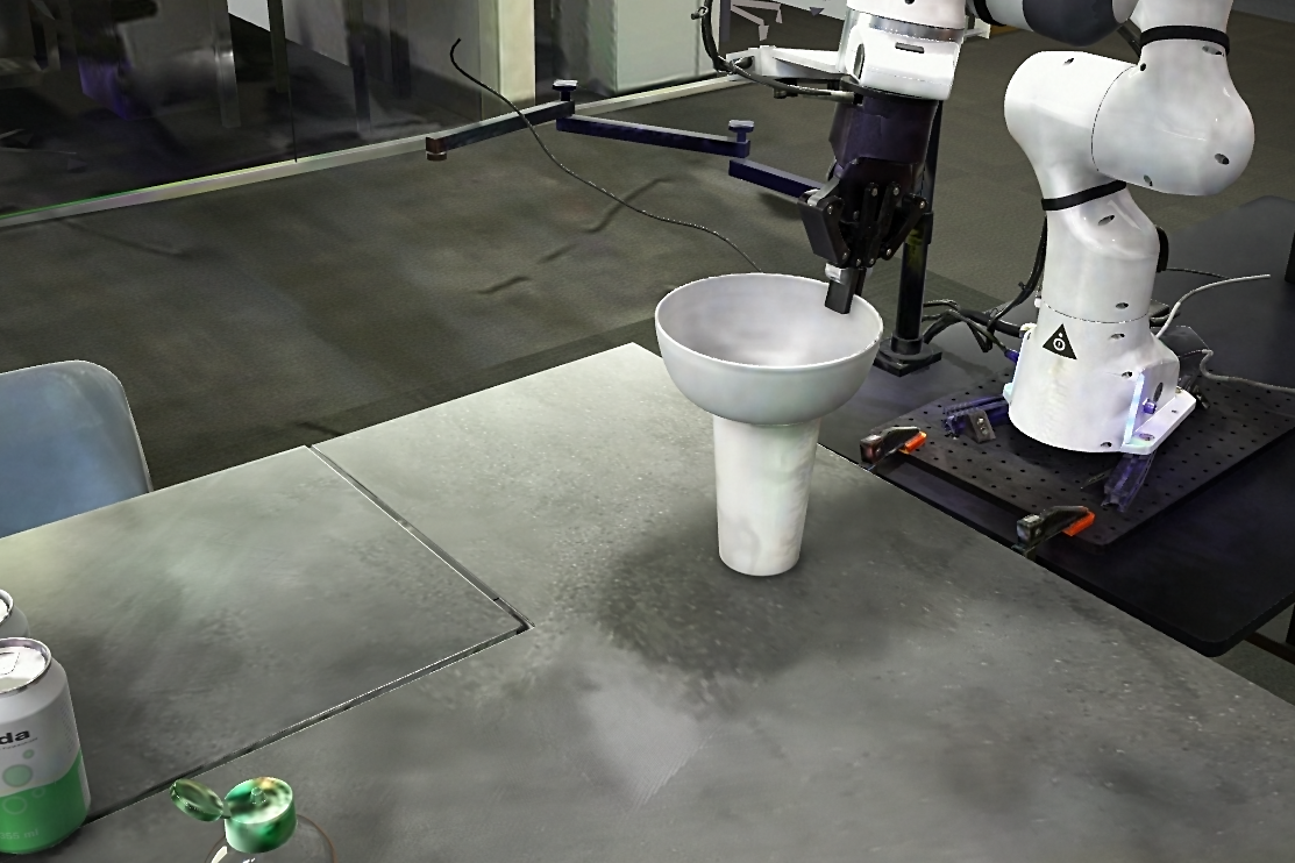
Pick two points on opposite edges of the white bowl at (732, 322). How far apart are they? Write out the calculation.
Actual size ≈ 15.9 cm
Edge pixels: (659, 349), (878, 349)
Size in the image = 878 - 659 = 219 px
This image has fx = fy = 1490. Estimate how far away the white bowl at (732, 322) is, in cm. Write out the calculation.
Distance from the camera = focal length · actual size / size in the image = 1490 · 15.9 / 219 = 108.2 cm
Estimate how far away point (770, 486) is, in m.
1.15
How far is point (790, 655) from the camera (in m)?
1.10
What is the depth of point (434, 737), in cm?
100.7
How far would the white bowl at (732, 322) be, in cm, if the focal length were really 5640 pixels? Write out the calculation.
Distance from the camera = focal length · actual size / size in the image = 5640 · 15.9 / 219 = 409.5 cm
